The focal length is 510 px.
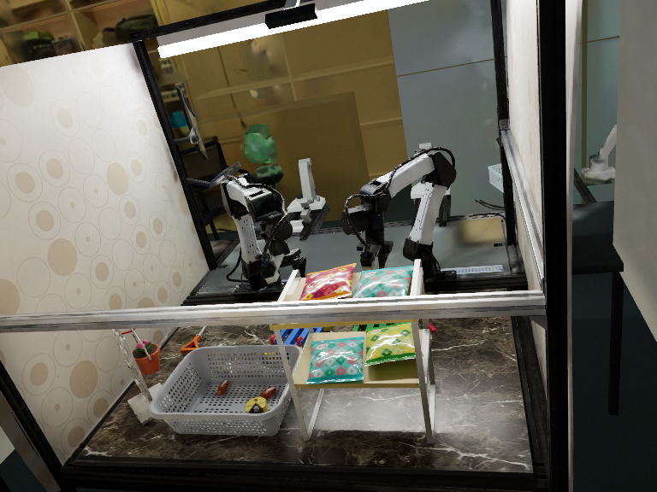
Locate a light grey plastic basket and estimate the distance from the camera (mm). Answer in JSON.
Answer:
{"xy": [264, 419], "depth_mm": 1153}

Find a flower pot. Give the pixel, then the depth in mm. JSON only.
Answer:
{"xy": [146, 358], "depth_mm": 1360}

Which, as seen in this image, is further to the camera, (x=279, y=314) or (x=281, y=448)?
(x=281, y=448)

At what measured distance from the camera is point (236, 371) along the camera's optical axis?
143.3 cm

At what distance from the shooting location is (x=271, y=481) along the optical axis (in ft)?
3.73

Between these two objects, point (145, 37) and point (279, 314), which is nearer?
point (279, 314)

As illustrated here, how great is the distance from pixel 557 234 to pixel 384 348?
501 mm

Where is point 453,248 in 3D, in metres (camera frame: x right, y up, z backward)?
(0.470, -0.008, -1.914)

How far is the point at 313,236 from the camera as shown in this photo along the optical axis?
228.9cm

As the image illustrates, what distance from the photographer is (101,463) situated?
50.40 inches

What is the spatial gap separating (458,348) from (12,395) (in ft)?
3.71

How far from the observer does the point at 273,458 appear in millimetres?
1176

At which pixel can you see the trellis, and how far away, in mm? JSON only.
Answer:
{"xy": [139, 408], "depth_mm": 1417}

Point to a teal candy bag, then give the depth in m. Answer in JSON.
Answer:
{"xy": [343, 360], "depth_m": 1.139}

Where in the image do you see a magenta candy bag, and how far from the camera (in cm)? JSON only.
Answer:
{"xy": [328, 284], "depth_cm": 110.8}

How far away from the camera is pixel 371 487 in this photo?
1.07 meters

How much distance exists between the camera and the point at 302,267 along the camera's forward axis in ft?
4.86

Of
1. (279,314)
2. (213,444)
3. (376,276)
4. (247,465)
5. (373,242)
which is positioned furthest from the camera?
(373,242)

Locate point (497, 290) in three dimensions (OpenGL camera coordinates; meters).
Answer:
(0.533, -0.142, -1.611)

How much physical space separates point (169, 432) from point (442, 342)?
769mm

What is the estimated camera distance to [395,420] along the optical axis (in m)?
1.20

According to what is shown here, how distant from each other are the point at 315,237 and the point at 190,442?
1.17m
